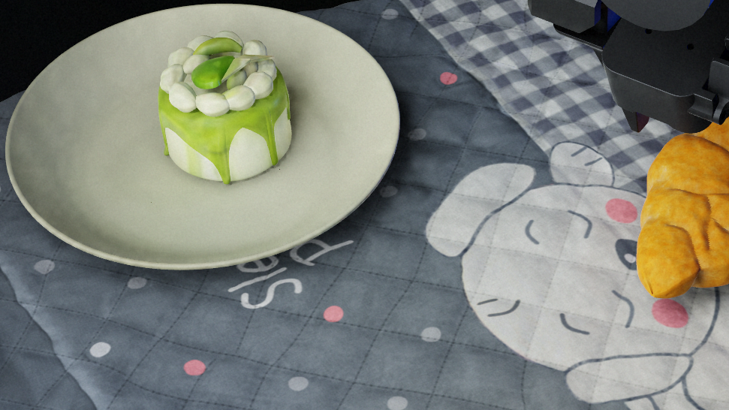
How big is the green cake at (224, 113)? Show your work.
True span ≈ 7.3 cm
Edge pixels: (214, 36), (233, 180)
Apparent span = sqrt((233 - 214)^2 + (180 - 36)^2) = 145 px
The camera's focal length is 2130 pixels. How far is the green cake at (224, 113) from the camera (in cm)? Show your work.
Depth = focal length * true span / apparent span = 2130 * 7.3 / 145 = 107.2 cm
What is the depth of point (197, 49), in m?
1.073
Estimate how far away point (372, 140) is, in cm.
108.3
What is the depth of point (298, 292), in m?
1.025
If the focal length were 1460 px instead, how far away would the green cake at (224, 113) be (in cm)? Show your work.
Depth = focal length * true span / apparent span = 1460 * 7.3 / 145 = 73.5 cm
